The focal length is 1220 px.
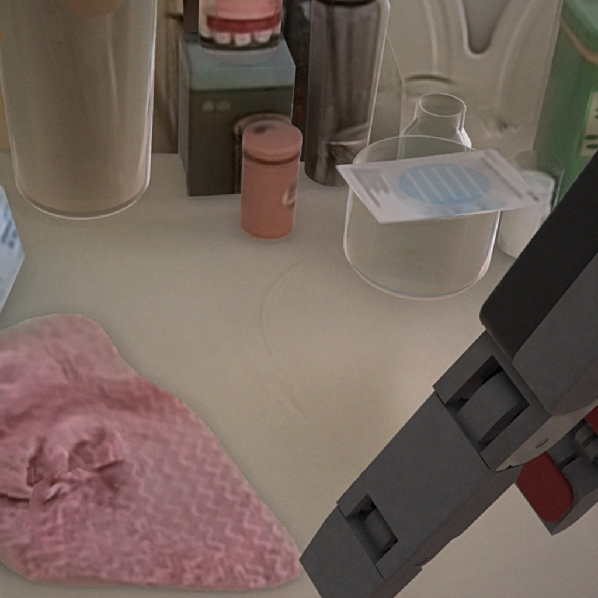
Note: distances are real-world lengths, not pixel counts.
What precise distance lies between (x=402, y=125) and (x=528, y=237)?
0.210 metres

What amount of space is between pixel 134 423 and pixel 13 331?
119 millimetres

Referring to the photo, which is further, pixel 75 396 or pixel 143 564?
pixel 75 396

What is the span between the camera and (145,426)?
76.0 cm

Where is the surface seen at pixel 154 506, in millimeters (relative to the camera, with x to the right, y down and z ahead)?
(-84, 120, 709)

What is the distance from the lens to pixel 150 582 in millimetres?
676

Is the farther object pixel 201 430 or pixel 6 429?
pixel 201 430

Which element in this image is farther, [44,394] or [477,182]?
[477,182]

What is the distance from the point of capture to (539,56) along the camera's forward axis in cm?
104.9

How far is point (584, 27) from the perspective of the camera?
0.864m

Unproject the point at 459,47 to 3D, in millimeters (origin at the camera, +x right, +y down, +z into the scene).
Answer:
(137, -214, 1036)

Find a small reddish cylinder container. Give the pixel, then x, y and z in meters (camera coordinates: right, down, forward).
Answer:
[274,183], at (-0.018, -0.086, 0.904)

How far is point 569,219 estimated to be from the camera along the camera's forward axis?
35.6cm

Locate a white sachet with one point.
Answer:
(445, 188)

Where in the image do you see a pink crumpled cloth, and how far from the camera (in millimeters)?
(83, 515), 698 millimeters

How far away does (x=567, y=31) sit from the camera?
35.17 inches

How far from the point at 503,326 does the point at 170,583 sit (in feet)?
1.163

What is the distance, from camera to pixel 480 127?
3.571ft

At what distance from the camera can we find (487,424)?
41.2 cm
